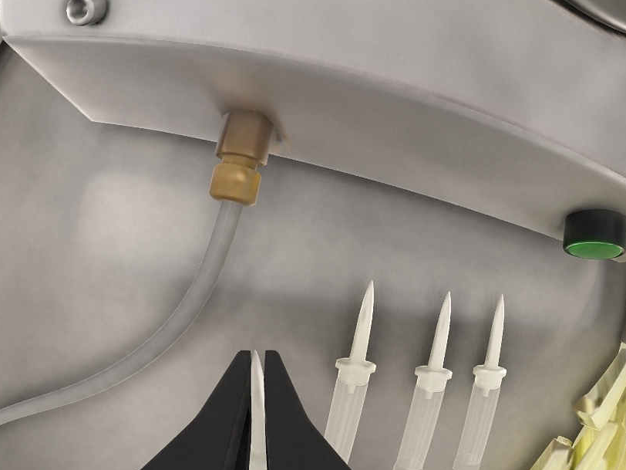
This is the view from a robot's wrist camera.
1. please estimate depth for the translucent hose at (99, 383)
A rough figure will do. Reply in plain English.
Around 11 cm.
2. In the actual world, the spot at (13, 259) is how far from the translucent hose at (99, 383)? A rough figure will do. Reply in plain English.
Best guess: 7 cm.
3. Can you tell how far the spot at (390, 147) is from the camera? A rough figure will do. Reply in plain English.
The spot at (390, 147) sits about 11 cm away.
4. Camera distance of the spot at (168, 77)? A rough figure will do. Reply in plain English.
Approximately 8 cm.
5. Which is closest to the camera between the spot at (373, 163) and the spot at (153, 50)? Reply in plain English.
The spot at (153, 50).
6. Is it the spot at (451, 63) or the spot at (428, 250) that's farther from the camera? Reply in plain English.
The spot at (428, 250) is further away.
